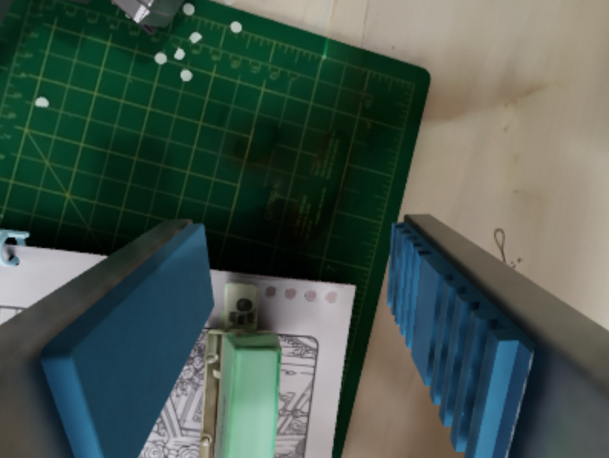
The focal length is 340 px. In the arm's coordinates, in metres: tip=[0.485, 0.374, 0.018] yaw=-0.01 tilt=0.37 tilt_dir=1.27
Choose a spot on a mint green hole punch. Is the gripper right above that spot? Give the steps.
Mint green hole punch: pixel (254, 414)
Going straight down, the gripper lands at: (283, 258)
Error right in the image ~ -0.013 m
Error up in the image ~ -0.055 m
Image right, in the arm's axes = (cos(yaw), sin(yaw)) = (cos(-0.01), sin(-0.01)) = (1.000, -0.010)
Image up, in the arm's axes = (-sin(yaw), cos(yaw)) = (0.010, 1.000)
Move = error right * image right + error up * image up = -0.013 * (1.000, -0.010) + (-0.055) * (0.010, 1.000) = (-0.014, -0.055) m
Target = tip + move = (0.485, 0.374) + (-0.014, -0.055) = (0.471, 0.319) m
Length of the move = sqrt((-0.014)**2 + (-0.055)**2) = 0.057 m
Lined up (within 0.02 m)? 0.057 >= 0.02, so no
